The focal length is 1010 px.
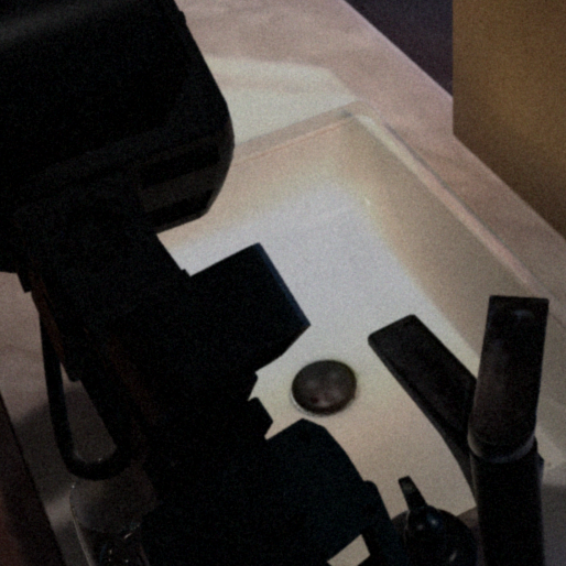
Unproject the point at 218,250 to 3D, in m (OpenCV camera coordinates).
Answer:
(-0.072, -0.036, 1.144)

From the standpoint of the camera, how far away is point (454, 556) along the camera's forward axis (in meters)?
0.631

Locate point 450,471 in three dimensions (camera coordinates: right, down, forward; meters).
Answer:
(0.154, 0.174, 0.910)

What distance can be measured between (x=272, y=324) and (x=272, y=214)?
0.901 meters

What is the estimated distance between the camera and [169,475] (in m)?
0.351

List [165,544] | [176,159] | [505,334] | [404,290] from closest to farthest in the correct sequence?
1. [165,544]
2. [176,159]
3. [505,334]
4. [404,290]

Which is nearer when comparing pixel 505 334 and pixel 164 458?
pixel 164 458

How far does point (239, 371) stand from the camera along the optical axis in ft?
1.105

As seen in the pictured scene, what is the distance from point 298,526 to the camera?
0.350 m

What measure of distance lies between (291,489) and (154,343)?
11.3 cm

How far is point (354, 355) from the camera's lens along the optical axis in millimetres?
1056

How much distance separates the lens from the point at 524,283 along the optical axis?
0.962 meters

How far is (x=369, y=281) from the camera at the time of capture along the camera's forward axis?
1.123m

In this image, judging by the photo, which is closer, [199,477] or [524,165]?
[199,477]

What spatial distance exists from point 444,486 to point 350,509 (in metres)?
0.569

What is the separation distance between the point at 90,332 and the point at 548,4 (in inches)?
24.88

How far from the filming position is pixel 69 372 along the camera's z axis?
408mm
